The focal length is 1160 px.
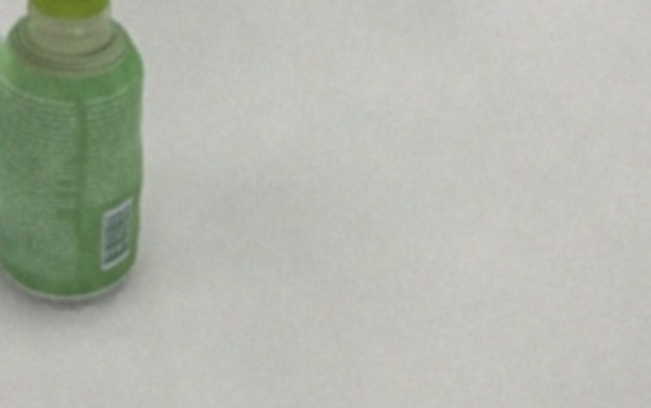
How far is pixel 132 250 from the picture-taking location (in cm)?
50.9

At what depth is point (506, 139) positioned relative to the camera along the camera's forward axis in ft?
2.103

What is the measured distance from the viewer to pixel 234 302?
20.53 inches

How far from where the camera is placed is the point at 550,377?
52.0 centimetres

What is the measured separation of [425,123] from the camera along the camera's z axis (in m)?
0.640

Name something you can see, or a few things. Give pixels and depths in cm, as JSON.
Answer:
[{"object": "green bottle", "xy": [89, 139], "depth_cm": 44.1}]

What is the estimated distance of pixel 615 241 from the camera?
59.3 centimetres

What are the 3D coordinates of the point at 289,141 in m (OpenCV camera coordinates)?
(-0.019, -0.033, 0.610)

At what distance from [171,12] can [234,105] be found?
91 mm

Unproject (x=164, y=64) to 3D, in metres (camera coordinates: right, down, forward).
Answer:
(-0.090, -0.078, 0.642)

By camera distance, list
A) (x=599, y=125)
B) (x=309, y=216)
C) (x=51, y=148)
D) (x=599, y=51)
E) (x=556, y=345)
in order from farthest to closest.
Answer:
1. (x=599, y=51)
2. (x=599, y=125)
3. (x=309, y=216)
4. (x=556, y=345)
5. (x=51, y=148)

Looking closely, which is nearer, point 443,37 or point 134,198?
point 134,198

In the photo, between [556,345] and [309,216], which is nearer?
[556,345]

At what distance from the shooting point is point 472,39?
2.323 feet

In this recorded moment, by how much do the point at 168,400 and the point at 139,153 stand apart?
103mm

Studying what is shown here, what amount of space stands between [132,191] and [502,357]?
182mm

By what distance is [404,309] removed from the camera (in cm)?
53.5
